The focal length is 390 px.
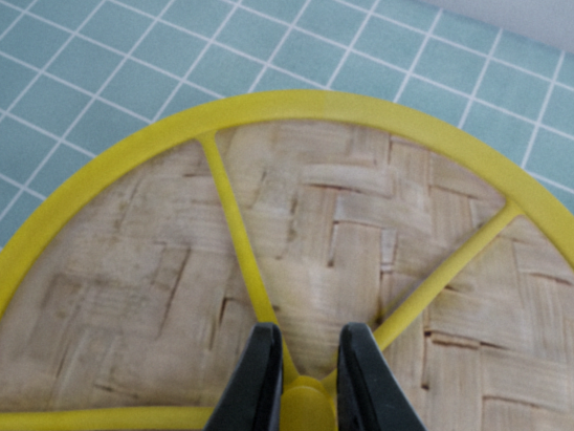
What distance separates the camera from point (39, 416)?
102mm

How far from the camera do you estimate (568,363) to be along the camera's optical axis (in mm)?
106

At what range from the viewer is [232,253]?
0.114 meters

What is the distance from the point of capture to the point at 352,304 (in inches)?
4.12

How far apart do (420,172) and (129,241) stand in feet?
0.321

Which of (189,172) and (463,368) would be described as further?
(189,172)

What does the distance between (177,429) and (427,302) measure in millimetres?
72

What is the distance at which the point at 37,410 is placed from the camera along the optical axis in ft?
0.351

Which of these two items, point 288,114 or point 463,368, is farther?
point 288,114

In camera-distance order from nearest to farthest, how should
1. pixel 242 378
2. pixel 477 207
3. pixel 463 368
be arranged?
1. pixel 242 378
2. pixel 463 368
3. pixel 477 207

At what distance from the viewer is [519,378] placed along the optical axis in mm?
101

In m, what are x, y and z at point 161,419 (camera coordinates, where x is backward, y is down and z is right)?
(-0.093, 0.049, -0.030)

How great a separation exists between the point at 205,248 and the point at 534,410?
10.0 centimetres

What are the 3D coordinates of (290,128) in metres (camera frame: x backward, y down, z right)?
(-0.140, -0.031, 0.001)

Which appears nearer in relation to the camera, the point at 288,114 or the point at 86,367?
the point at 86,367

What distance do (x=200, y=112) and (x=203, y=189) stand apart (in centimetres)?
3.5

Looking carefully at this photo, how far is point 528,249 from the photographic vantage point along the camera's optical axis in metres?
0.122

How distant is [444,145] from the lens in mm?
139

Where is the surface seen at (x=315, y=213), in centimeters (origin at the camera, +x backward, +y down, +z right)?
(-11.7, -0.1, 0.9)

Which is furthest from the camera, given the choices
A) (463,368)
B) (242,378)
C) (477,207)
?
(477,207)

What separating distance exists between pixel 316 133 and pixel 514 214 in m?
0.072

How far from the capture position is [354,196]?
0.121m

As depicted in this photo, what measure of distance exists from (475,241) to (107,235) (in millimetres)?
115
